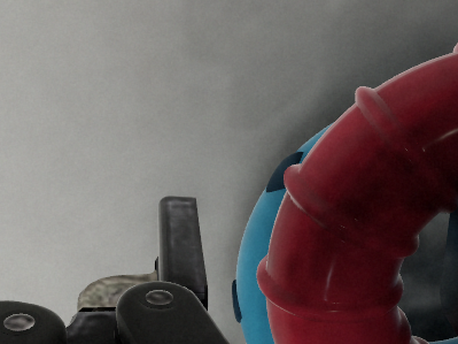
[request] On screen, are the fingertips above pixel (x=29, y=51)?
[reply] No.
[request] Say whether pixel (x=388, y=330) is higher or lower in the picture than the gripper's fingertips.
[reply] Lower.
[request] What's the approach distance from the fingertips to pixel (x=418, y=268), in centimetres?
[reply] Approximately 4.7 cm.
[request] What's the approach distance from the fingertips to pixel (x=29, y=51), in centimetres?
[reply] Approximately 4.0 cm.
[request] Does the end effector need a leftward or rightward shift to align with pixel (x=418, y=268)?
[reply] Right.
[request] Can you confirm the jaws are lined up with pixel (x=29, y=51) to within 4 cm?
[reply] No.
